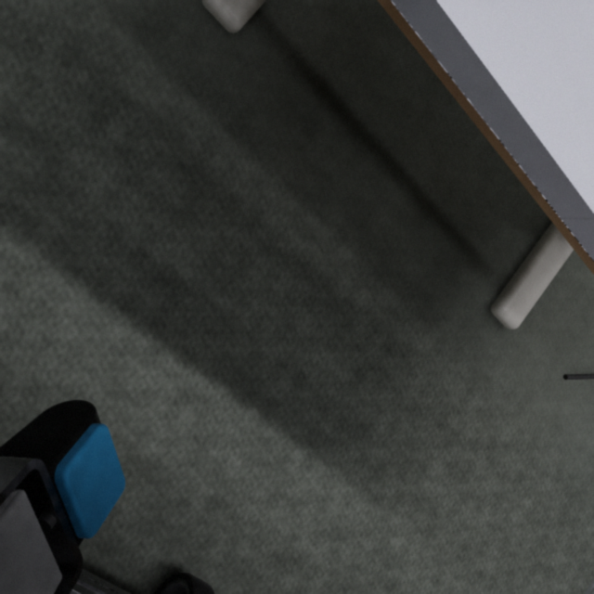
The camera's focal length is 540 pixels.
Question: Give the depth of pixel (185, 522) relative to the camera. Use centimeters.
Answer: 82.1 cm.

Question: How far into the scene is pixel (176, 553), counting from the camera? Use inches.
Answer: 32.4 in.

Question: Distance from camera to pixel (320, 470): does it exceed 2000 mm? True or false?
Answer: False.

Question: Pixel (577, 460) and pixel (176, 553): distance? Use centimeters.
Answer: 81.8 cm.

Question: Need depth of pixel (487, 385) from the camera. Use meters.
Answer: 1.004 m.

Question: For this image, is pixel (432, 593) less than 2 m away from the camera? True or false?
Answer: True.

